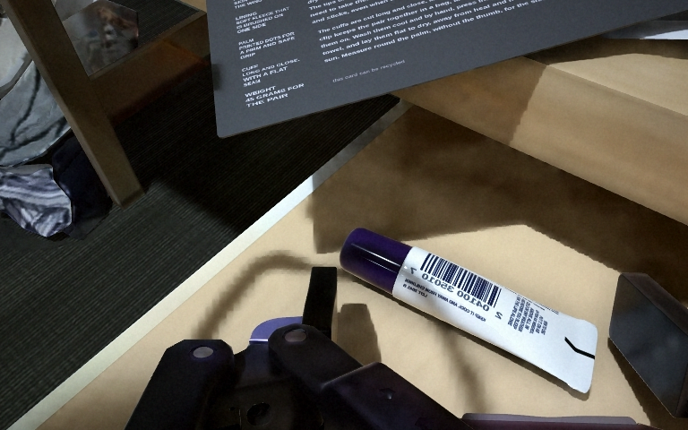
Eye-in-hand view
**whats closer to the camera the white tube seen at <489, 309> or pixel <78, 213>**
The white tube seen at <489, 309> is closer to the camera.

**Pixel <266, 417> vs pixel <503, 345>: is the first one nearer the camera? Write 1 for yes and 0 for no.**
1

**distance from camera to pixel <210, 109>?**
That's 52.3 inches.

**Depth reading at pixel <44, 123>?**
Estimated at 42.7 inches.

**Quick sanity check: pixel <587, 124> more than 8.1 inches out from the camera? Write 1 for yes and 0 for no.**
0

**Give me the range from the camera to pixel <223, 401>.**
It's roughly 4.1 inches from the lens.

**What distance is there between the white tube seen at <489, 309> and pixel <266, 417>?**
Approximately 3.0 inches.

